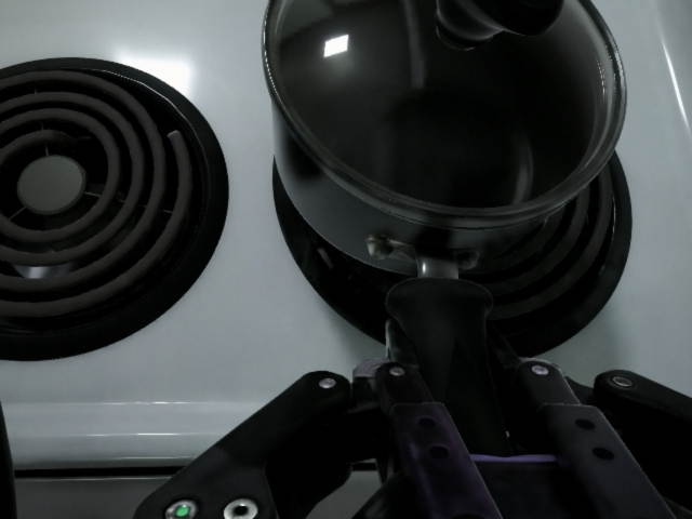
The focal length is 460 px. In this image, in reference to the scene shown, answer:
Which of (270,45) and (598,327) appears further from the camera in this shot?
(598,327)

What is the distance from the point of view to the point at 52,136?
26.7cm

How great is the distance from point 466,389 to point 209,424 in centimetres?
15.0

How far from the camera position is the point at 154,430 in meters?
0.225

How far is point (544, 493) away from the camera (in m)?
0.083

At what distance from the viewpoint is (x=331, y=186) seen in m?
0.172

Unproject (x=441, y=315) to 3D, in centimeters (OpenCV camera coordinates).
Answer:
(3.0, 1.8, 14.7)

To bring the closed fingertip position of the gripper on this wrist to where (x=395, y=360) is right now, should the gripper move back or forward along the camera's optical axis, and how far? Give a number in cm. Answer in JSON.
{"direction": "back", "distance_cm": 3.4}

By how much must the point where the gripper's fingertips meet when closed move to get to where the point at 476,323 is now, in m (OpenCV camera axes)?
(0.009, -0.010, -0.021)

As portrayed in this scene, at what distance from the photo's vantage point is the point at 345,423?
11.5 cm

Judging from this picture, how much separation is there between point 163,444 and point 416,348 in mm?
148

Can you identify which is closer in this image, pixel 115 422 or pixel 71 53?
pixel 115 422

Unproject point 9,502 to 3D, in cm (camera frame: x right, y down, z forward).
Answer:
(-11.4, 8.2, 15.7)

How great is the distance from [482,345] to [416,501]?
7.6 cm

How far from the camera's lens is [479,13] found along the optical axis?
14.6cm

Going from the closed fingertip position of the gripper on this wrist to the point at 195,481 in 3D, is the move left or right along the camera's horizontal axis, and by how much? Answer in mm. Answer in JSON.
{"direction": "left", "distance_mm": 60}

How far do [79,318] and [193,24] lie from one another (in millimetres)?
207

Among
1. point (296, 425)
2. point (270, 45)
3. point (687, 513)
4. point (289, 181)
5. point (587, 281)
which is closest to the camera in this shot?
point (687, 513)

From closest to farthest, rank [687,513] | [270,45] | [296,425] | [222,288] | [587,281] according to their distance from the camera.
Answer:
[687,513], [296,425], [270,45], [222,288], [587,281]

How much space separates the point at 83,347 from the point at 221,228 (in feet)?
0.312

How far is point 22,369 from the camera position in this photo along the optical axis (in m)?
0.237

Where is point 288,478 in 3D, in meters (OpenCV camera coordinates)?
(-0.012, 0.047, 0.099)

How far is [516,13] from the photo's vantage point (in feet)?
0.448

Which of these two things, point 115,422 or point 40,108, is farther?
point 40,108

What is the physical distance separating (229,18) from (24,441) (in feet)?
0.925

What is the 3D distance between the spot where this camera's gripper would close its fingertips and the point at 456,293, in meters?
0.026

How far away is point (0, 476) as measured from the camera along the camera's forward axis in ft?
0.508
